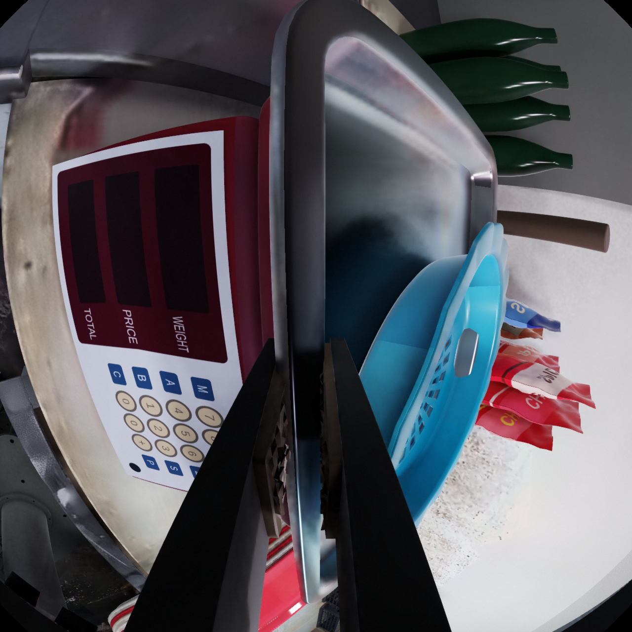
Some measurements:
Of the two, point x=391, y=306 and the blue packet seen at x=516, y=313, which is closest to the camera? The closer one is point x=391, y=306.
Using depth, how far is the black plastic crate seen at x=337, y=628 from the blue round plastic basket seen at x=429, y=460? Somewhere around 147 cm.
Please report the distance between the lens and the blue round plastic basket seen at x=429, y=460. The blue round plastic basket seen at x=429, y=460 sits about 23 cm away.
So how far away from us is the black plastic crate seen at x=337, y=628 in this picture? 82 cm or so.
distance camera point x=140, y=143 The depth is 11 cm.
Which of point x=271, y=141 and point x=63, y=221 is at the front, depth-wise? Point x=271, y=141, I think.
